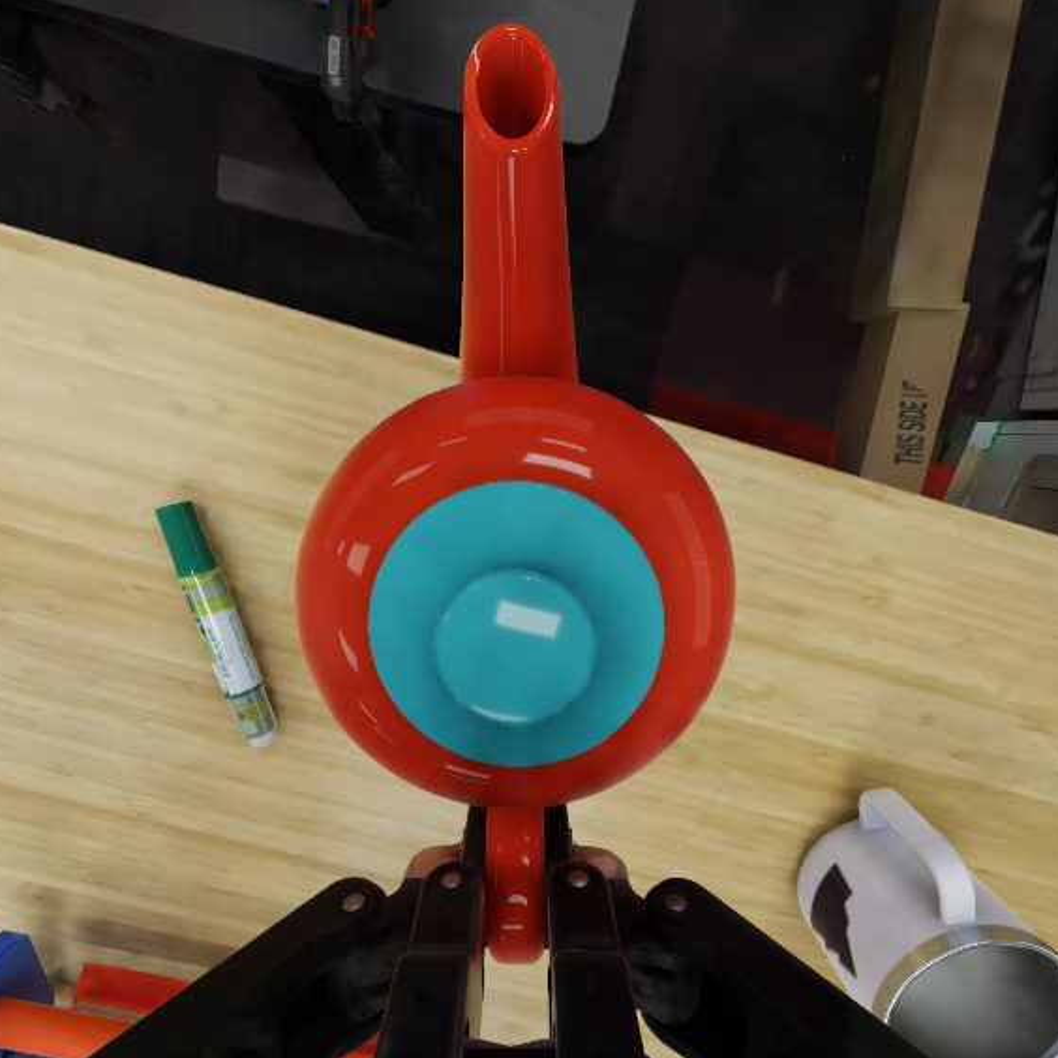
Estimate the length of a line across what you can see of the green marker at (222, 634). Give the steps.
Physical size ≈ 9.7 cm
Opposite edges: (199, 574), (264, 746)
Size in the image = √((264 - 199)² + (746 - 574)²) = 184 px
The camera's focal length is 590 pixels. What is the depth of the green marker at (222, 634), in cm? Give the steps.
Depth = focal length × physical size / size in the image = 590 × 9.7 / 184 = 31.1 cm
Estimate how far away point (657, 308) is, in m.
1.10
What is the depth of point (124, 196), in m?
1.06
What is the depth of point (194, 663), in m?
0.32
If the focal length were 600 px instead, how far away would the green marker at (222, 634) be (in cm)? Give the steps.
Depth = focal length × physical size / size in the image = 600 × 9.7 / 184 = 31.6 cm
